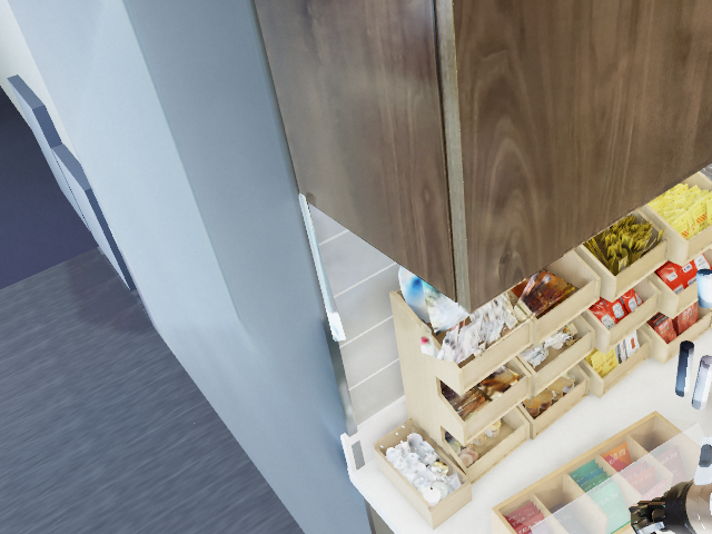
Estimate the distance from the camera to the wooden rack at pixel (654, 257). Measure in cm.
Somewhere near 116.2 cm.
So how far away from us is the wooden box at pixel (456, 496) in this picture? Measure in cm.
It's roughly 111.1 cm from the lens.
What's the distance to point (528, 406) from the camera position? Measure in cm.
Somewhere near 124.9 cm.
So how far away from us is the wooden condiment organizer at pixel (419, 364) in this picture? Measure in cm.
Its depth is about 108.6 cm.
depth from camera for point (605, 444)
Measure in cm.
Its depth is about 108.8 cm.
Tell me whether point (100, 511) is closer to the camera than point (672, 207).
No
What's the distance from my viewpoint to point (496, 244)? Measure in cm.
Its depth is about 62.4 cm.
